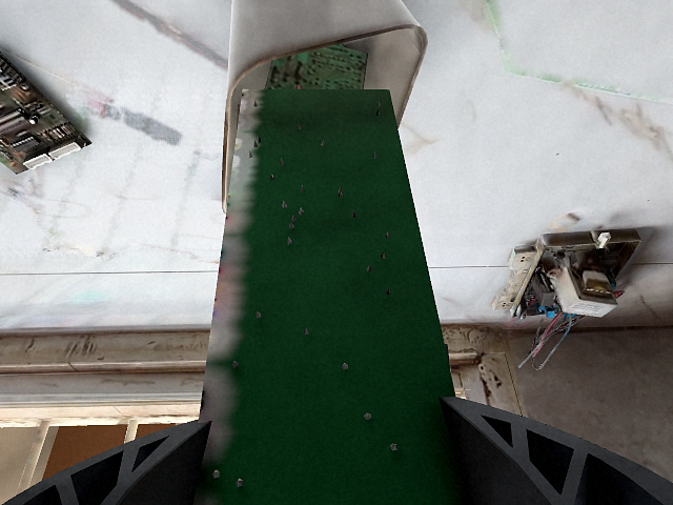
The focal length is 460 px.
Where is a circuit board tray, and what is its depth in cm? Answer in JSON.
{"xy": [577, 264], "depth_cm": 40.2}
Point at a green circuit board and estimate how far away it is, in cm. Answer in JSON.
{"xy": [355, 359], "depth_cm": 11.9}
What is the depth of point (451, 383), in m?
0.12
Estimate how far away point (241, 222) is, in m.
0.15
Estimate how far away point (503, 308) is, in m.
0.48
